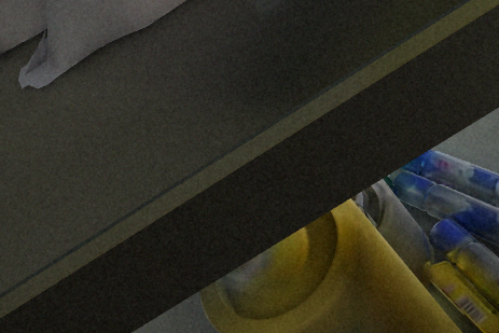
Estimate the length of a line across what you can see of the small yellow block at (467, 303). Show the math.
True size: about 2.3 cm
Opposite edges: (460, 311), (479, 292)
Size in the image = sqrt((479 - 460)^2 + (311 - 292)^2) = 27 px
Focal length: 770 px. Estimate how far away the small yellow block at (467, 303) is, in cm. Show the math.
Depth = focal length * true size / size in the image = 770 * 2.3 / 27 = 65.6 cm
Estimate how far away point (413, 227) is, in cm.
69.2
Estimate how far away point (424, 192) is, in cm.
74.3
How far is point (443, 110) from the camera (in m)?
0.312
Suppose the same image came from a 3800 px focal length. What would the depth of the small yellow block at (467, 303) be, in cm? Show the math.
Depth = focal length * true size / size in the image = 3800 * 2.3 / 27 = 323.7 cm
